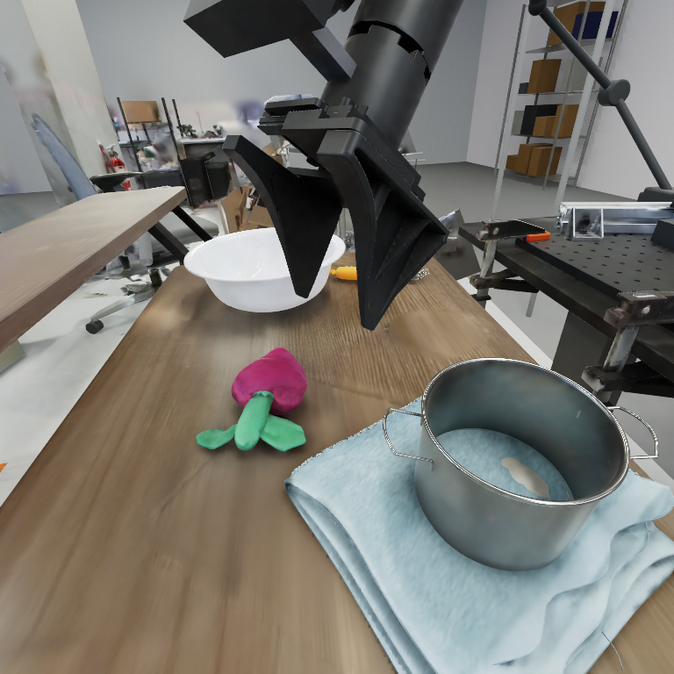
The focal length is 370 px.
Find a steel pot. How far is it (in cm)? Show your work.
Pixel: (584, 428)
Edges: (431, 525), (573, 381)
Size in pixels = sqrt((573 - 431)^2 + (525 - 381)^2) = 202 px
True size: about 11.2 cm
Distance = focal length * true size / size in pixels = 370 * 11.2 / 202 = 20.5 cm
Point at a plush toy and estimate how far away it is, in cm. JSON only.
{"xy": [268, 377], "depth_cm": 30.8}
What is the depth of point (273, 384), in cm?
30.4
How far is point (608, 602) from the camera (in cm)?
18.7
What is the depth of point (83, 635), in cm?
19.2
